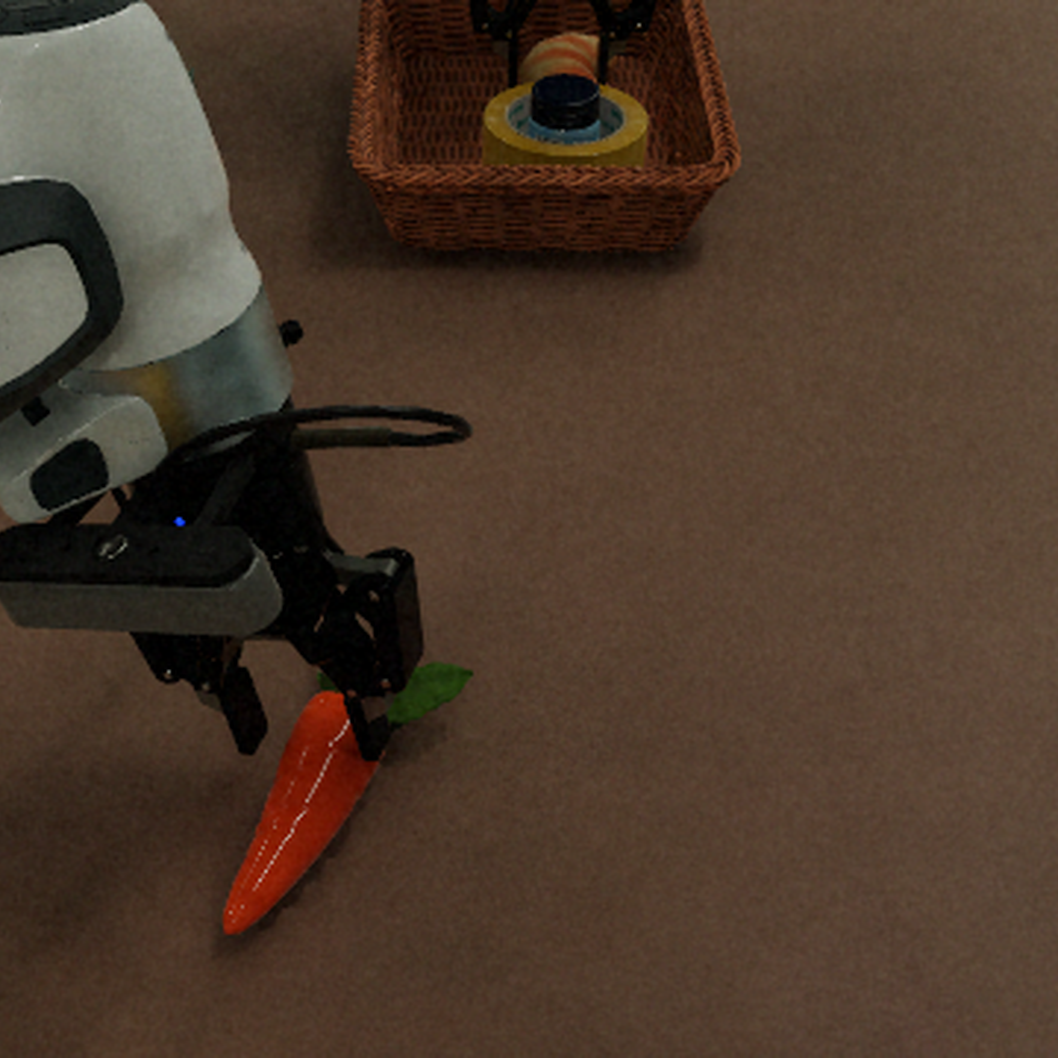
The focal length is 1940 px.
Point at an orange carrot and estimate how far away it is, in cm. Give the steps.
Position in the image: (321, 777)
Opposite edges: (267, 801), (334, 832)
Span in the image = sqrt((334 - 267)^2 + (832 - 801)^2) = 74 px
True span ≈ 3.3 cm
Depth = focal length * true span / span in the image = 1940 * 3.3 / 74 = 86.5 cm
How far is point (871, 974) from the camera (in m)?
0.814
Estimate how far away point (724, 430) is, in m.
1.114
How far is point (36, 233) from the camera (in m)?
0.662
